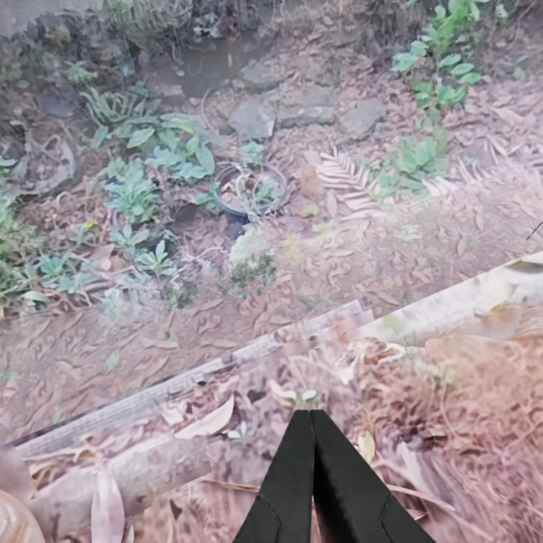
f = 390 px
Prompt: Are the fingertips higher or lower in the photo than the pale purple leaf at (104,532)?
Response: higher

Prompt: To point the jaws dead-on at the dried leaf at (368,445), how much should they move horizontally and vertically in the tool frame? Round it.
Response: 0.06 m to the right and 0.15 m down

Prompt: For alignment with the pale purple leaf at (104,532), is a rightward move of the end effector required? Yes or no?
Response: no

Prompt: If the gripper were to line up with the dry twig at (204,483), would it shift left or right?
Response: left

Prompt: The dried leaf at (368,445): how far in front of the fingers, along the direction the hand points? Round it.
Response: 0.15 m

